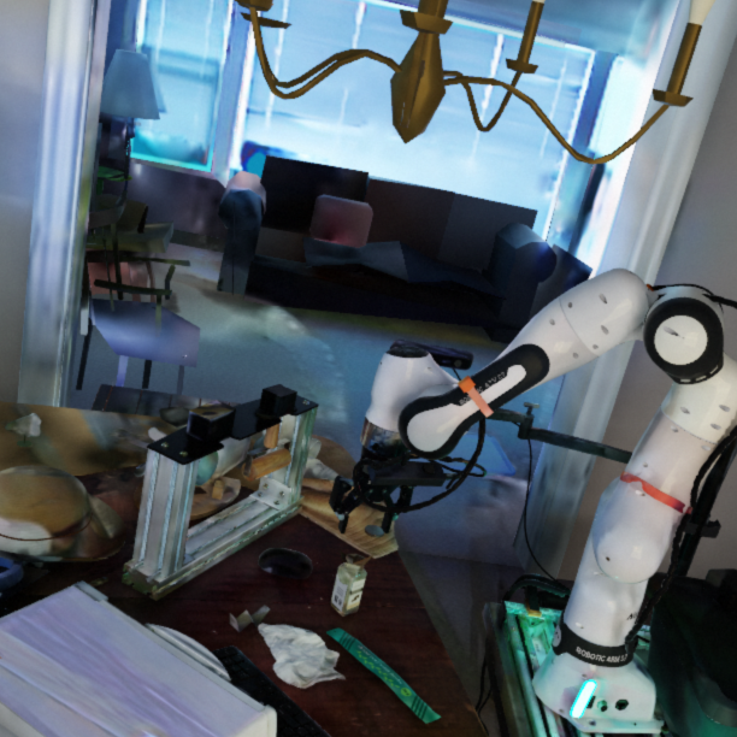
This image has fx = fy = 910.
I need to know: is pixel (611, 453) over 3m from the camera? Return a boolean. false
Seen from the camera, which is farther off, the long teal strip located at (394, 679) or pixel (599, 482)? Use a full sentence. Of the long teal strip located at (394, 679) and pixel (599, 482), the camera is farther from pixel (599, 482).
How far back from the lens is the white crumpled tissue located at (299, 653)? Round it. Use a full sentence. As far as I can tell, the white crumpled tissue located at (299, 653) is 1.5m from the camera.
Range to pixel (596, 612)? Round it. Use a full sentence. As far as I can tell, pixel (596, 612) is 1.4m from the camera.
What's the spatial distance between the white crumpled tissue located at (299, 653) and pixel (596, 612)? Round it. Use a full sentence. distance from the white crumpled tissue located at (299, 653) to pixel (596, 612) is roughly 0.5m
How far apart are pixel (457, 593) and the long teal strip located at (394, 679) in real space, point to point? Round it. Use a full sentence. Measured point to point, pixel (457, 593) and the long teal strip located at (394, 679) are 1.8m apart.
